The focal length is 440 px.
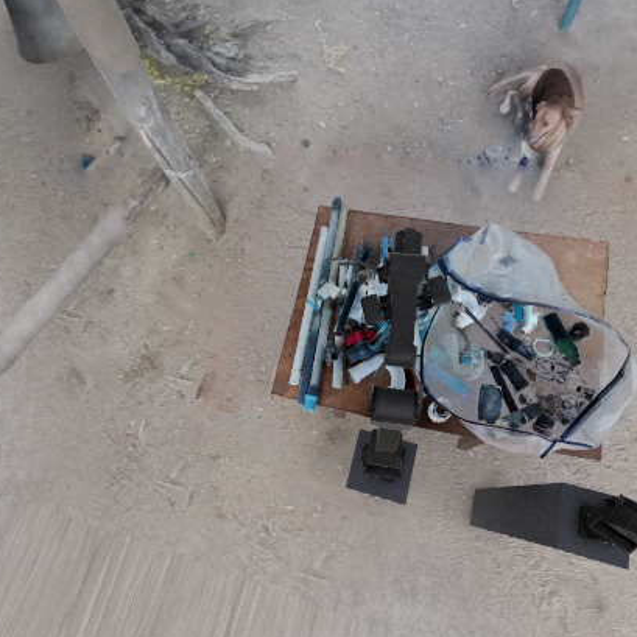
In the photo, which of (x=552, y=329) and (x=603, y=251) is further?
(x=603, y=251)

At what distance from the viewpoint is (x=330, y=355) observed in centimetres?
107.5

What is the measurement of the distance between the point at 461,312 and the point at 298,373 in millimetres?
431

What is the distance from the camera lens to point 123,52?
130.2 centimetres

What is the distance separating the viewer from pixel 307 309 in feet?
3.815

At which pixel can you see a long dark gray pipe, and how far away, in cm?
(315, 318), 115.5 cm

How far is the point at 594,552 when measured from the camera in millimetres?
902

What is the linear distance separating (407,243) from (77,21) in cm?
108.7

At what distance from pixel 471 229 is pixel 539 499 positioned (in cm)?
71.5

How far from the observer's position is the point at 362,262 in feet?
3.735

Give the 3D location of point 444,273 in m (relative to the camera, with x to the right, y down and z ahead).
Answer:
(0.281, -0.100, 0.989)

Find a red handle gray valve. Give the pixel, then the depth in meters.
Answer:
(360, 354), 1.084 meters

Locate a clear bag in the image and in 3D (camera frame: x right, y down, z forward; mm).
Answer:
[606,368], at (666, 116, 1018)

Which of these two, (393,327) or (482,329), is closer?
(393,327)

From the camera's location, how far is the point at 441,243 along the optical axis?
121.4 centimetres

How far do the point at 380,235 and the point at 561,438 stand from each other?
2.215ft

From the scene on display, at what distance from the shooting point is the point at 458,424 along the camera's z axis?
1027 millimetres

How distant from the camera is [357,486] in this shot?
99.9cm

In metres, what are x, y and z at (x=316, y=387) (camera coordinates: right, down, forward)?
(-0.004, 0.169, 1.077)
